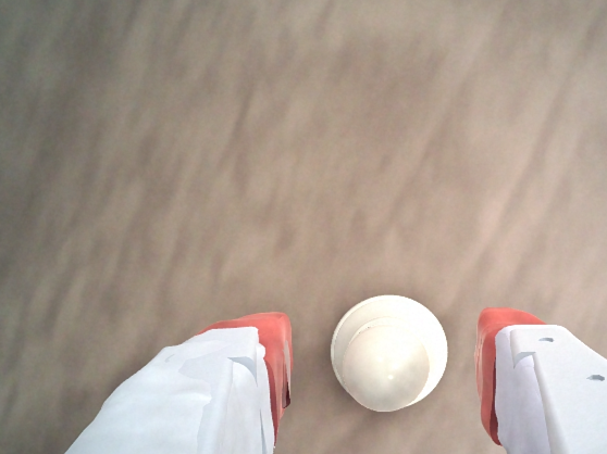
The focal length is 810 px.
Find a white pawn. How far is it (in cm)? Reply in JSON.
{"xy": [410, 362], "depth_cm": 11.0}
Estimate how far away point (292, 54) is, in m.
0.139
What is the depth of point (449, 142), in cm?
14.0
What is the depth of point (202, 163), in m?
0.140
